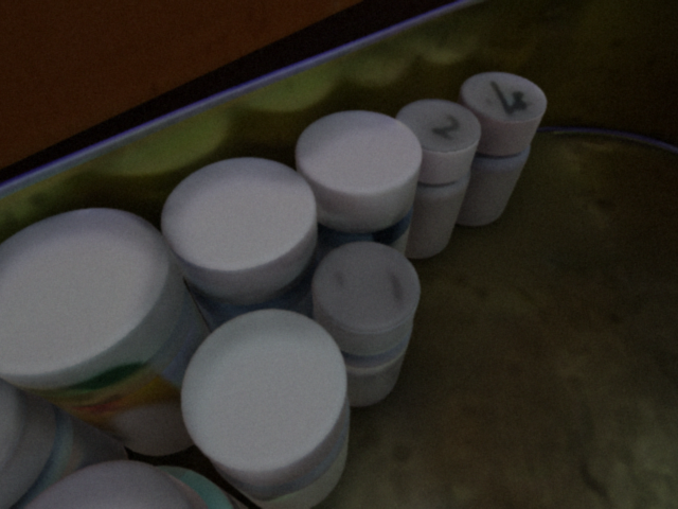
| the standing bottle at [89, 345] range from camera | 6.7 centimetres |
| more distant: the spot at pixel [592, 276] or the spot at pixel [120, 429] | the spot at pixel [592, 276] |
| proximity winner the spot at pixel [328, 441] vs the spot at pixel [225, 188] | the spot at pixel [328, 441] |
